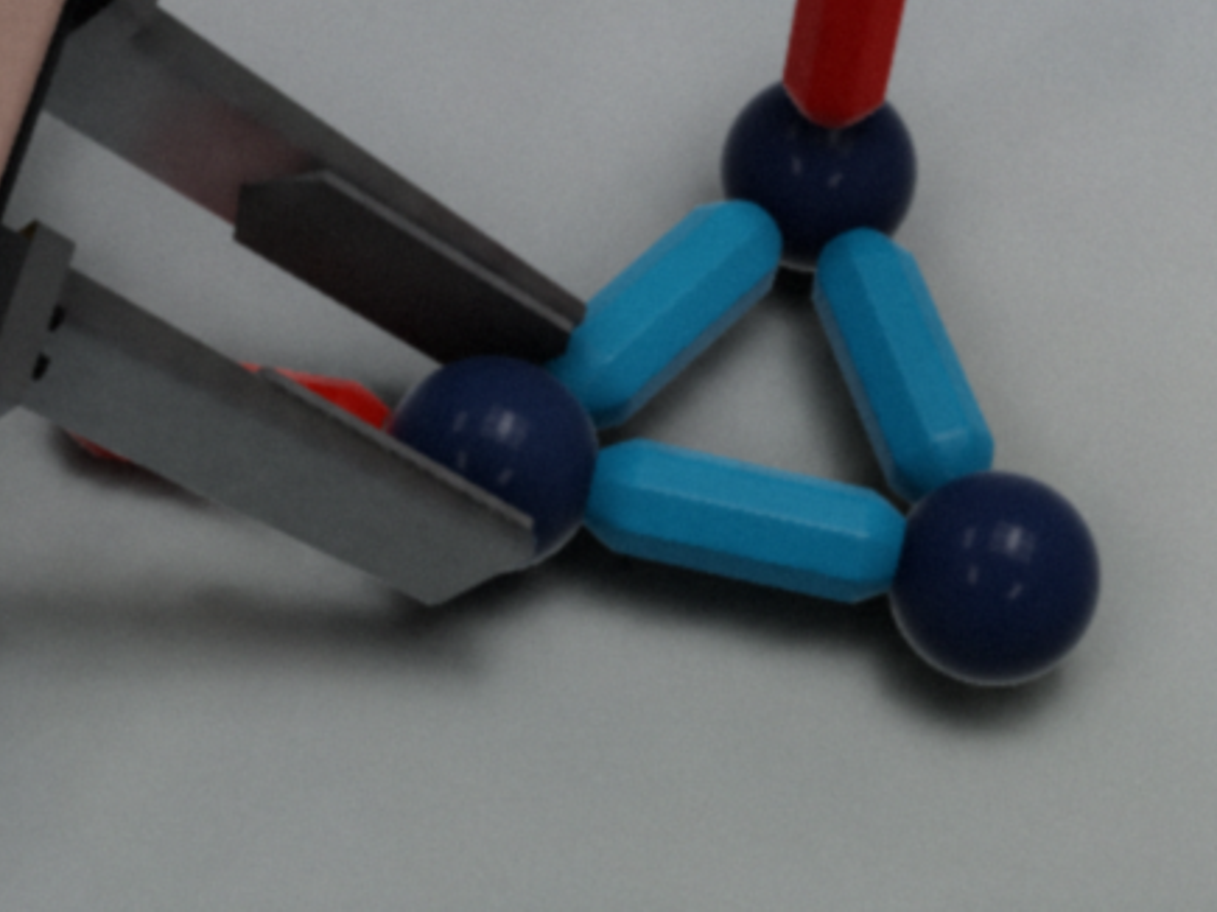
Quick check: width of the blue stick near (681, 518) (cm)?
1.8 centimeters
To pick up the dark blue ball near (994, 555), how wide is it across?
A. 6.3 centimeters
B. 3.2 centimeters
B.
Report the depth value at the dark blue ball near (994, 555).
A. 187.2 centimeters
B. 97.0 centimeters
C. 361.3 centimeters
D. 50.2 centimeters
D.
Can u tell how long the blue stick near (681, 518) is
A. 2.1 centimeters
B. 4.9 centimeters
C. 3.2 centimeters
B.
